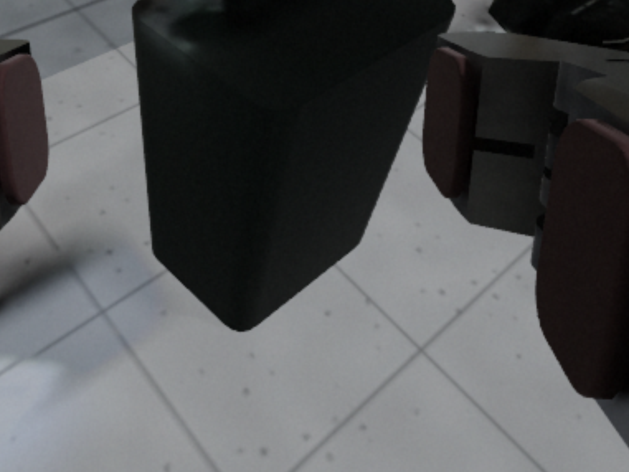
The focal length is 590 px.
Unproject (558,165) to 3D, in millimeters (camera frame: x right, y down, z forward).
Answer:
(30, -10, 78)

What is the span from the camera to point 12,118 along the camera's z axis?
0.360 ft

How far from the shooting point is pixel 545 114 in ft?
0.355

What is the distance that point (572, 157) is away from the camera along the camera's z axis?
0.074 meters

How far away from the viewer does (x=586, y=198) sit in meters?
0.070

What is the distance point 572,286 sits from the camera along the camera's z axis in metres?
0.075

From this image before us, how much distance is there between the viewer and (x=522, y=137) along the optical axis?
11.2cm

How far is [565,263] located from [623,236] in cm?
1.5

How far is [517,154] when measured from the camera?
0.376 ft

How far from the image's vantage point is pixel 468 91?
0.115 meters

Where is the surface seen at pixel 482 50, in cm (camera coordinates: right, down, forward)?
(3.3, -3.7, 11.7)

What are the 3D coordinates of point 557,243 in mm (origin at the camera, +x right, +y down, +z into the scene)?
(30, 0, 79)

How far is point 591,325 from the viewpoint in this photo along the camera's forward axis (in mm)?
70
